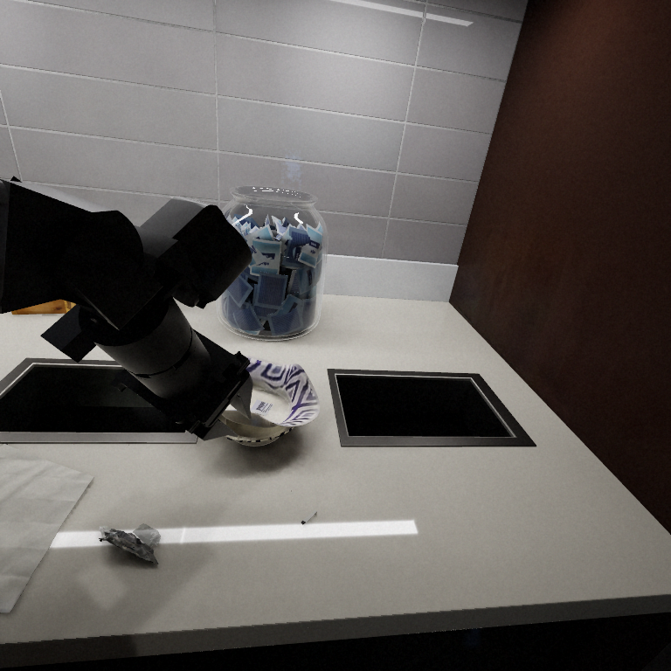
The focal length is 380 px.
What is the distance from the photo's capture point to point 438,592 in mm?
355

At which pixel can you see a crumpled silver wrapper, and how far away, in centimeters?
(132, 546), 35.1 centimeters

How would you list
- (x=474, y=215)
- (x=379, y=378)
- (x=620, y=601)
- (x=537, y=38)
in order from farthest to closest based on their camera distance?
(x=474, y=215) → (x=537, y=38) → (x=379, y=378) → (x=620, y=601)

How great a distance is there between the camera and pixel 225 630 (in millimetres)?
312

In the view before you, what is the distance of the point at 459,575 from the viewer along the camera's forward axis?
372 mm

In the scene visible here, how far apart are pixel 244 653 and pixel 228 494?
7.75 inches

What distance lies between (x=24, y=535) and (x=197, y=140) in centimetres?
74.4

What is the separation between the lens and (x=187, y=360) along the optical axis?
29.2 centimetres

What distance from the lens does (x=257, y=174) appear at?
84.4 centimetres

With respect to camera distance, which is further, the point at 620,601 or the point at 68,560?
the point at 620,601

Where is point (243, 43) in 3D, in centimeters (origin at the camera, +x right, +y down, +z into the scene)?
(-17.7, -56.2, 73.3)

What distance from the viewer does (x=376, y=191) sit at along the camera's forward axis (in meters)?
0.892

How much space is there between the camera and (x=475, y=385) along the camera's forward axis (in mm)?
679

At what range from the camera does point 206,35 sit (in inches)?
28.36

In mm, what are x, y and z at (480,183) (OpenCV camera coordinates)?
(345, -361, 907)

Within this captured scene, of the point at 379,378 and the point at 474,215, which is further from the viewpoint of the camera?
the point at 474,215

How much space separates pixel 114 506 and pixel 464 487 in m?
0.396

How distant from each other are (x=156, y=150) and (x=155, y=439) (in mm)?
628
